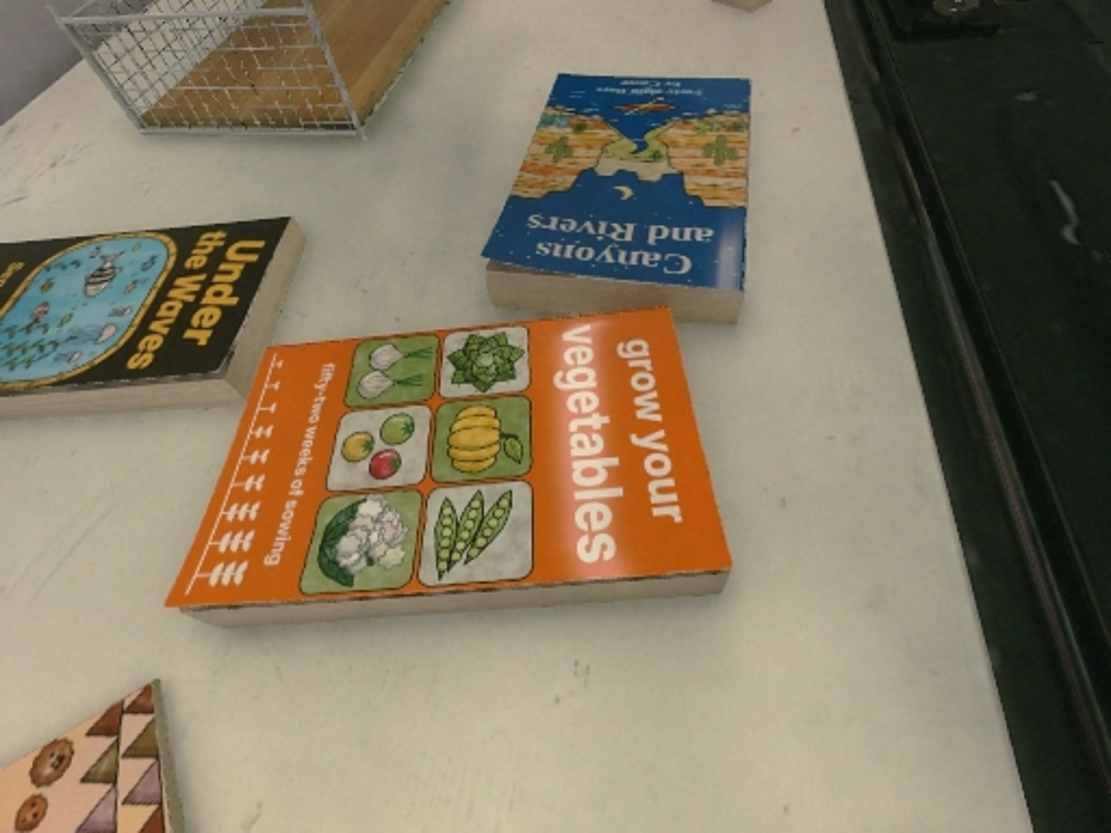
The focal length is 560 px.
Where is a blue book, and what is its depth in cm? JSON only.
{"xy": [675, 207], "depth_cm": 30.4}
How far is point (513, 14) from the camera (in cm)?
52.1
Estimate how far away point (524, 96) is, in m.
0.436
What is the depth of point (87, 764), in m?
0.198
